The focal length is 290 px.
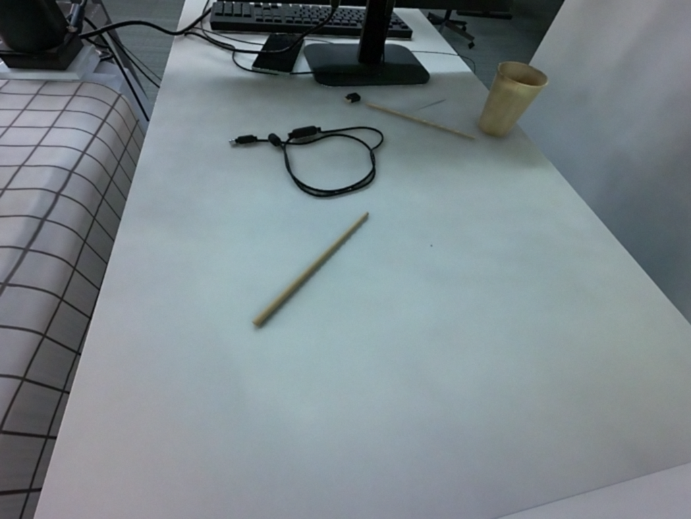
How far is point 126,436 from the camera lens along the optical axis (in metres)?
0.21

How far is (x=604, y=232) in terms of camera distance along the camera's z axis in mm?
385

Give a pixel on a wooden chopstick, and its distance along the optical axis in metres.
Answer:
[259,321], 0.262 metres

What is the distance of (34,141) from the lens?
1.189 ft

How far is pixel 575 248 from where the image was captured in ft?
1.19

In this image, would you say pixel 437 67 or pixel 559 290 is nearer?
pixel 559 290

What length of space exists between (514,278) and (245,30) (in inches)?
27.22

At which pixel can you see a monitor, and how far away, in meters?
(357, 55), 0.559 meters

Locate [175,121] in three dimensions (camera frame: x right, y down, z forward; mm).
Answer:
(-244, -197, 418)

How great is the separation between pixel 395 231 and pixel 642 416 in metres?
0.28

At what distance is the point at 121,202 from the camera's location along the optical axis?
42.9 centimetres

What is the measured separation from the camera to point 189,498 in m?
0.20

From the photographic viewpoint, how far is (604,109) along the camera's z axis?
785 mm

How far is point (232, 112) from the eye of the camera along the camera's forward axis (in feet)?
1.46

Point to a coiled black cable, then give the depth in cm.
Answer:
[298, 134], 41.5 cm

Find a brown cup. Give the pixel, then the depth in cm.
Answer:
[508,90], 42.2 cm

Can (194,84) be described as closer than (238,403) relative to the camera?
No

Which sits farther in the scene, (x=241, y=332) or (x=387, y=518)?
(x=241, y=332)

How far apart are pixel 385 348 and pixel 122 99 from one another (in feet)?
1.83

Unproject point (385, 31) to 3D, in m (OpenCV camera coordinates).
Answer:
(0.071, -0.400, 0.512)

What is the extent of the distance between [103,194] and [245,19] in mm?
479
